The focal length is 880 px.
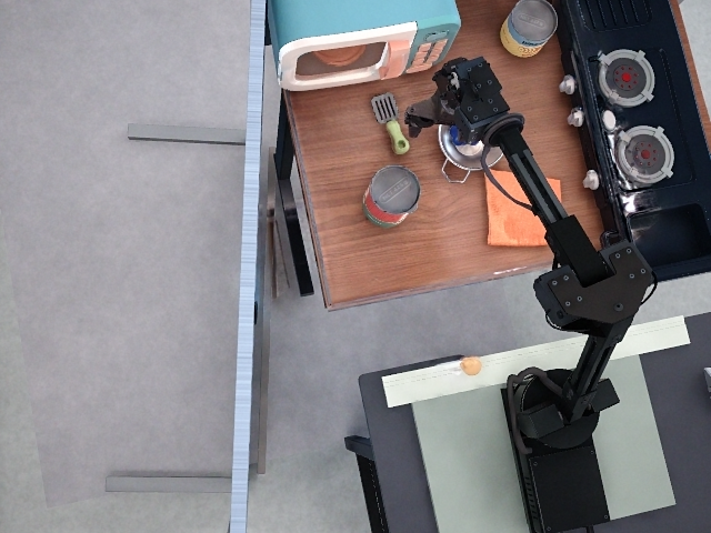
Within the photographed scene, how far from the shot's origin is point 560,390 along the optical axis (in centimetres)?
104.3

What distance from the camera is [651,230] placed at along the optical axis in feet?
4.005

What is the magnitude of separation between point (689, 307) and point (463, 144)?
3.190 feet

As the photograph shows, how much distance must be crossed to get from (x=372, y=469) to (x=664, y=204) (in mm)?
744

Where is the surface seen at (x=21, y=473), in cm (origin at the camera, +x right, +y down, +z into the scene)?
(-65.4, 40.6, 173.0)

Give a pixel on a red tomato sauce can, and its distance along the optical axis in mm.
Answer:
(384, 194), 1122 mm

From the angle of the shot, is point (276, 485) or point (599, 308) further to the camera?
point (276, 485)

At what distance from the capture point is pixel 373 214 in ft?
3.790

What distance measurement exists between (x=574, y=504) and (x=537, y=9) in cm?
66.0

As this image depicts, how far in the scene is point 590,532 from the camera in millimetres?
1099

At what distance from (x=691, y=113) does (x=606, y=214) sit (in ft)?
0.608

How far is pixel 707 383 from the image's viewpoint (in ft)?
3.988

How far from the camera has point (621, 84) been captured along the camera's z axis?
1.213m

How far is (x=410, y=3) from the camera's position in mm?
1084

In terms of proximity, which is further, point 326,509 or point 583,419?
point 326,509

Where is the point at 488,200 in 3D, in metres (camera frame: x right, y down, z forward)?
(0.181, -0.090, 1.206)

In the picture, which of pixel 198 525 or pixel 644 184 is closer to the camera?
pixel 644 184

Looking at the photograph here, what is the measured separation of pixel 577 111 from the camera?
1213 mm
